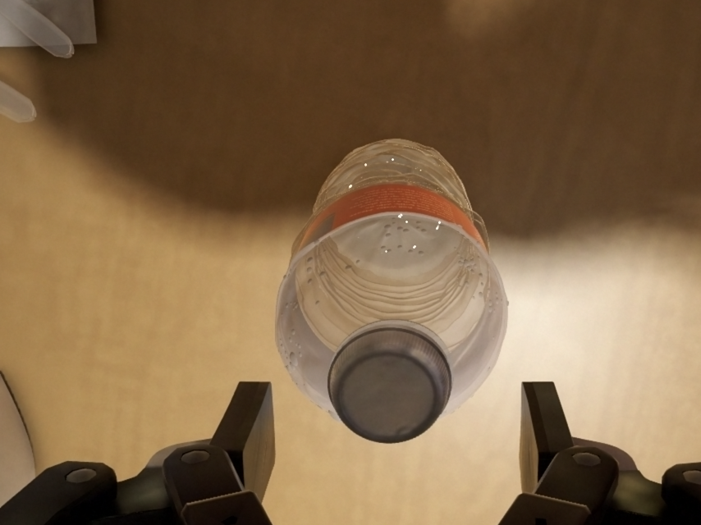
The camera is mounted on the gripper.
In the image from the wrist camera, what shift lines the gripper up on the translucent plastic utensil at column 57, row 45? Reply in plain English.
Needs 0.145 metres to the left and 0.078 metres up to point at the translucent plastic utensil at column 57, row 45.
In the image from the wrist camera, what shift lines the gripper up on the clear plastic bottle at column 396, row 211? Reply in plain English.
Needs 0.001 metres to the left and 0.038 metres up to point at the clear plastic bottle at column 396, row 211.
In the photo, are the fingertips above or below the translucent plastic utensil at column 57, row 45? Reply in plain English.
In the photo, the fingertips are below the translucent plastic utensil at column 57, row 45.
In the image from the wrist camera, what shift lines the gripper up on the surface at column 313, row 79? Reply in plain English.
Needs 0.040 metres to the left and 0.064 metres up to point at the surface at column 313, row 79.
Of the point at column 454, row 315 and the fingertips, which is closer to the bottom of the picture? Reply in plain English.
The fingertips are closer to the bottom edge than the point at column 454, row 315.
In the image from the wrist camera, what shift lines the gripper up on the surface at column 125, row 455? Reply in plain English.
Needs 0.139 metres to the left and 0.115 metres down to point at the surface at column 125, row 455.
